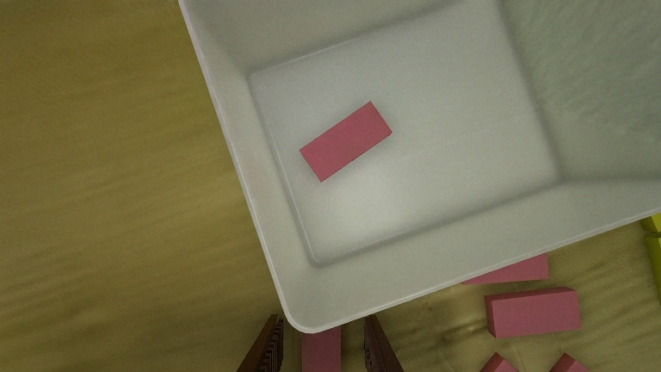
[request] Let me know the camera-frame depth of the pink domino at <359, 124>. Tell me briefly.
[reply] Estimated at 0.147 m.
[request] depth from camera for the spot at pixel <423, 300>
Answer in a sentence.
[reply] It's 0.156 m away.
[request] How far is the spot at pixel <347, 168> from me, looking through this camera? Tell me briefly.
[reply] 0.154 m.
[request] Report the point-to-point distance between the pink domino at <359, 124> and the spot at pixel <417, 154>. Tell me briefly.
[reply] Approximately 0.036 m.
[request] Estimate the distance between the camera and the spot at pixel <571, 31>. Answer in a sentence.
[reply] It's roughly 0.125 m from the lens.
